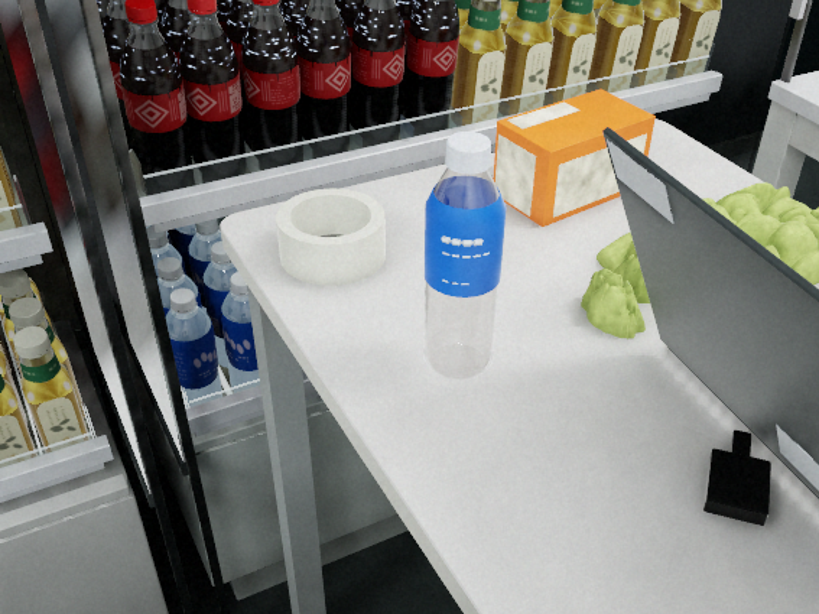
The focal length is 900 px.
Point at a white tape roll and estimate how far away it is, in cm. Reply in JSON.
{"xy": [321, 266], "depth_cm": 84.0}
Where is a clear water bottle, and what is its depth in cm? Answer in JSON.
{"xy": [458, 311], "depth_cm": 70.2}
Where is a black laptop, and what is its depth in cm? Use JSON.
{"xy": [724, 322], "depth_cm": 61.8}
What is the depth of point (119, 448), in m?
1.679
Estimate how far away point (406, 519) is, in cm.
66.0
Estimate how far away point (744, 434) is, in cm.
70.4
